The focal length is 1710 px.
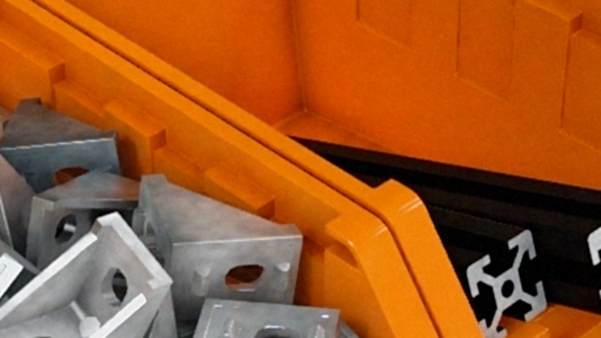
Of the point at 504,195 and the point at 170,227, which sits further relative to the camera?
the point at 504,195

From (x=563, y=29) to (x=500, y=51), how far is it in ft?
0.088

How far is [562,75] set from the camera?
438 millimetres

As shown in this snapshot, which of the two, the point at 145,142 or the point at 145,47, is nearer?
the point at 145,142

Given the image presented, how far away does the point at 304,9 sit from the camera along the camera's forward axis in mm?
507

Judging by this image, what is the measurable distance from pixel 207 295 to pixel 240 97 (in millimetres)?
157

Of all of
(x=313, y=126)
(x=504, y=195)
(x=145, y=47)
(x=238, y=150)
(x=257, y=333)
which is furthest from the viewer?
(x=313, y=126)

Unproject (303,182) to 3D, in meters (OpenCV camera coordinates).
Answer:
(0.001, 0.003, 0.364)

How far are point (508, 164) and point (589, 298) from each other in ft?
0.343

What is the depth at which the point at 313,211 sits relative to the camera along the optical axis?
0.363 metres

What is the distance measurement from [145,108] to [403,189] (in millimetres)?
71

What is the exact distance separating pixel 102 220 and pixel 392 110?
17.5cm

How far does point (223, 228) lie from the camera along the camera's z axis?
1.171 feet

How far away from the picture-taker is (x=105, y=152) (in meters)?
0.391

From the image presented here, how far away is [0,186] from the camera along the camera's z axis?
1.226 ft

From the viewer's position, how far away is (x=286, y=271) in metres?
0.360

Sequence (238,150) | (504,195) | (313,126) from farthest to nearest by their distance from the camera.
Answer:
(313,126) → (504,195) → (238,150)

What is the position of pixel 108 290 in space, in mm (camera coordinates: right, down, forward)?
(-39, 25, 346)

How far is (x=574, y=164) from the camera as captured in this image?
44.9cm

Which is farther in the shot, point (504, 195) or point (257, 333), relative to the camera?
point (504, 195)

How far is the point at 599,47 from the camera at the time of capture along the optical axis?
0.426 metres

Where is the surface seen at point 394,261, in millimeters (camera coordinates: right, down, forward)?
(19, 19, 353)

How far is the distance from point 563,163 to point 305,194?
0.369 feet
